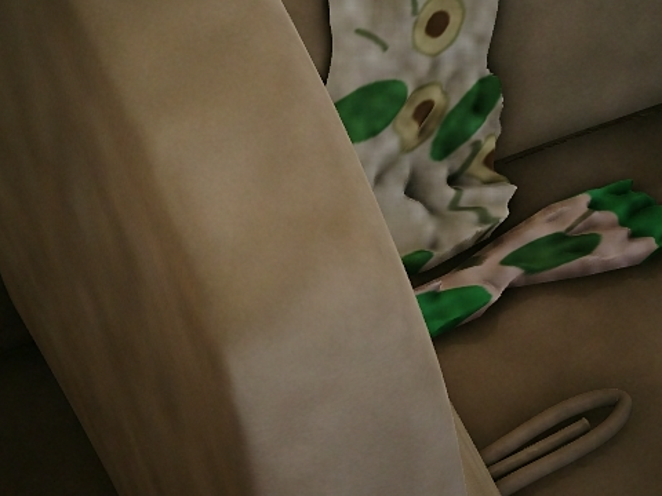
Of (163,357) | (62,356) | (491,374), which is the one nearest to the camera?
(163,357)

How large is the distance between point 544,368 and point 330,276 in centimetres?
72.3

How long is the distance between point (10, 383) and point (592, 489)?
15.46 inches

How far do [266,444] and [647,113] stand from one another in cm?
89.0

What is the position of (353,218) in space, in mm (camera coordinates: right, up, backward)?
(10, 13, -1547)

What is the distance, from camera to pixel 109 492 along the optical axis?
2201 mm

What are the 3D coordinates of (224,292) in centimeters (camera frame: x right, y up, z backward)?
(-4.7, -2.0, -152.2)

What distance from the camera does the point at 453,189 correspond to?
91.14 inches

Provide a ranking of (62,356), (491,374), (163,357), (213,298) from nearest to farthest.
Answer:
(213,298) → (163,357) → (62,356) → (491,374)

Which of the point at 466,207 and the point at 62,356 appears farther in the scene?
the point at 466,207

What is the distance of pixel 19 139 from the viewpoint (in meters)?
1.90

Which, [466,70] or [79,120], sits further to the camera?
[466,70]

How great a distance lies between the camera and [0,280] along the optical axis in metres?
2.26

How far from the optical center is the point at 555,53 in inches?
92.01

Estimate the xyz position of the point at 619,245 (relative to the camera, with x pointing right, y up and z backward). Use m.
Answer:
(0.191, 0.001, -2.281)

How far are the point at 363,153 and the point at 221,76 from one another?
0.69m

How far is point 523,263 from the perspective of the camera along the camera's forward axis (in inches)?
89.52

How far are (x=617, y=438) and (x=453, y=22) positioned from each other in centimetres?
30.5

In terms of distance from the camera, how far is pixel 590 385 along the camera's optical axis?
2.22 metres

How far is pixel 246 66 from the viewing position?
160.7cm

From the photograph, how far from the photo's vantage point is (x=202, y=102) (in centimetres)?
159.6

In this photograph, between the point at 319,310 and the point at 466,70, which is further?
the point at 466,70

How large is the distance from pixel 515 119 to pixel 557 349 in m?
0.19
